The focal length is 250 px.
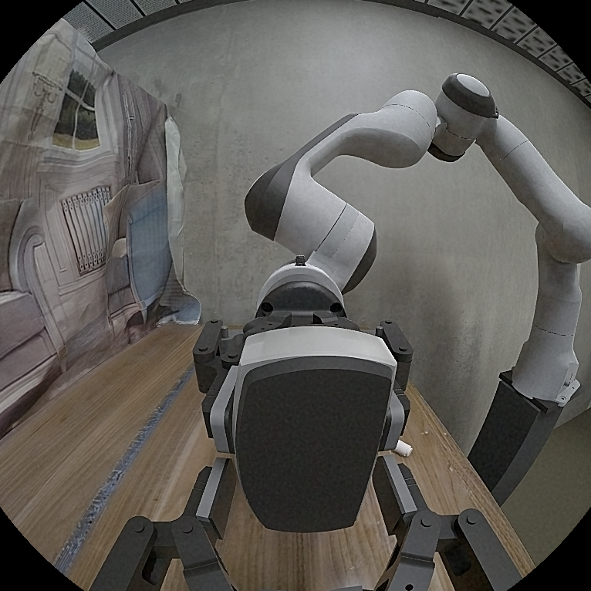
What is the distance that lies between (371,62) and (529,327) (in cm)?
133.4

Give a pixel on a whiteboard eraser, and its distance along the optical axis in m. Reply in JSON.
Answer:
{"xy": [331, 413], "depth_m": 0.070}

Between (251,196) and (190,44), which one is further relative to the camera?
(190,44)

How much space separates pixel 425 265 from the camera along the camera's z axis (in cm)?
78.4

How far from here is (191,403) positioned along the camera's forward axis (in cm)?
39.8

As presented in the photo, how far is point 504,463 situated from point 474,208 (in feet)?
2.739

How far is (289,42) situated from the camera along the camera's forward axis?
632mm

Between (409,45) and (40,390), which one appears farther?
(409,45)

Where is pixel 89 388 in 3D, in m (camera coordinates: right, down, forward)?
(-0.436, 0.197, 0.378)

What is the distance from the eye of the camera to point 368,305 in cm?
81.8

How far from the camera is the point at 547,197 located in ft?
0.848

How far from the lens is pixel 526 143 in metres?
0.268

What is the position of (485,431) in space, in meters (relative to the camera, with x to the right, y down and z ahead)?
(0.470, 0.336, 0.427)

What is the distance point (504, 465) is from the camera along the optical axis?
0.325 m

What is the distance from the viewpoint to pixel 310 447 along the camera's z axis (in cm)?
7.3

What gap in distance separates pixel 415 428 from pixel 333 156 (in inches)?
17.23

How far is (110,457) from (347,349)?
0.383 m

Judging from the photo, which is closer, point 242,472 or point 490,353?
point 242,472
